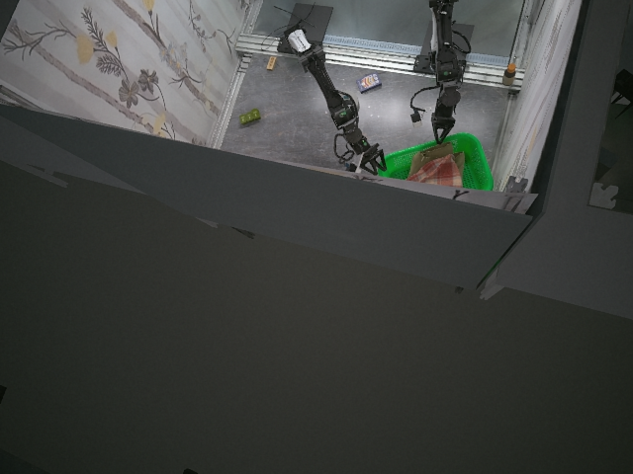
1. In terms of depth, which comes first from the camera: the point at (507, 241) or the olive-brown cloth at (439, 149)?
Looks like the point at (507, 241).
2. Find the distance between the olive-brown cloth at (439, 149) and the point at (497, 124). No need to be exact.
My estimate is 0.3 meters.
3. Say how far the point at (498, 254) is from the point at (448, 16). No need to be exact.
It comes to 0.9 meters.
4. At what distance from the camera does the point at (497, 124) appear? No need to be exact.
1.8 meters or so.
